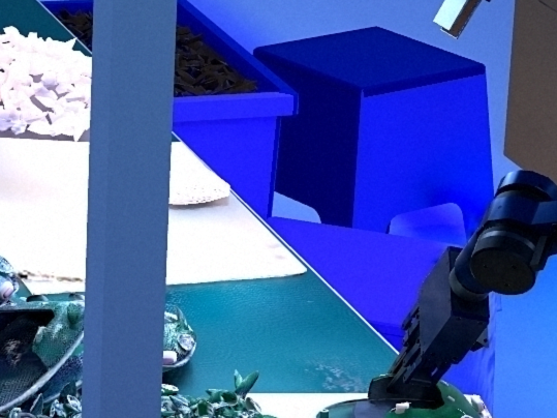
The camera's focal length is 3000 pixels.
[request] The spot at column 526, row 263 — depth?
[reply] approximately 271 cm
[request] Compute the depth of the spot at column 235, row 62 in camera coordinates.
[reply] approximately 485 cm
[request] The spot at column 482, row 232 is less than 640 cm from camera, true?
[reply] yep
[request] Estimate depth: the spot at column 12, row 165.
[reply] approximately 393 cm
[request] Tell me whether the spot at column 445, row 258 is closer to the camera than the spot at column 272, row 238.
[reply] yep
